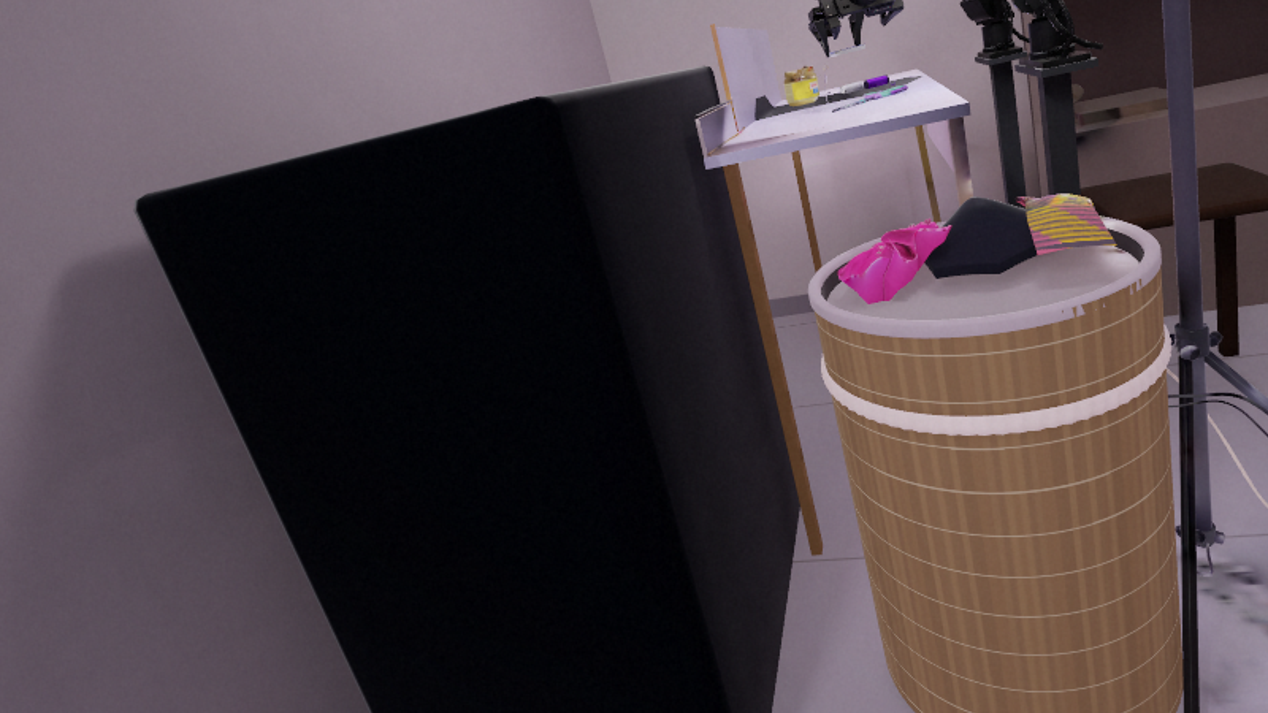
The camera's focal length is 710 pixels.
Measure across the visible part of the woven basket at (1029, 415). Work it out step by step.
True size ≈ 35.8 cm
Edges: (856, 516), (1172, 485)
Apparent size = √((1172 − 856)² + (516 − 485)²) = 318 px
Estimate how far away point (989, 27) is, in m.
1.60
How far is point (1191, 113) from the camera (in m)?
0.89
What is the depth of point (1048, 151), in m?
1.21
